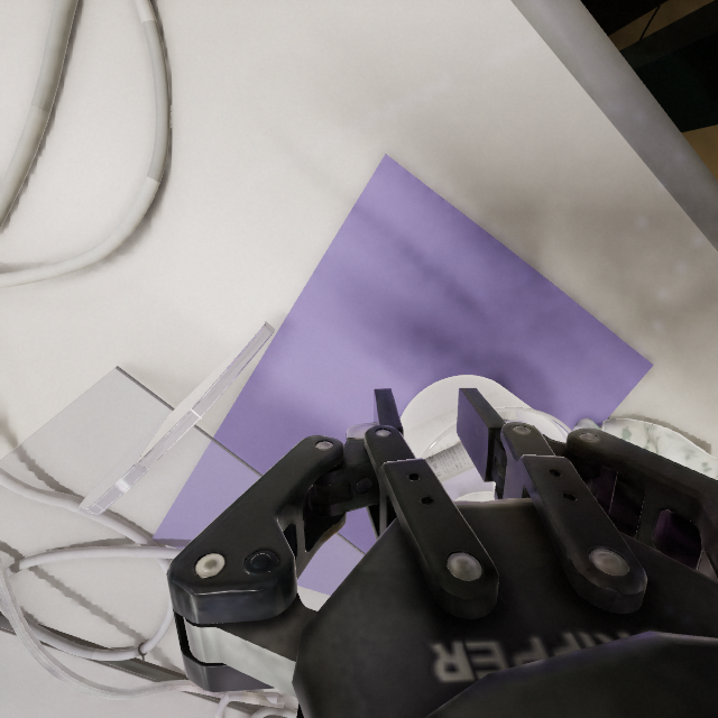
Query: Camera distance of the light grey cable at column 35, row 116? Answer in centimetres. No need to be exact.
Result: 21
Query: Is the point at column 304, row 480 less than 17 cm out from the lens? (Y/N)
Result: Y
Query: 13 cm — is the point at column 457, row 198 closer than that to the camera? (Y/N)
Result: N
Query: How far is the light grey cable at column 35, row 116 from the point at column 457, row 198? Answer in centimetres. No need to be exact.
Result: 24
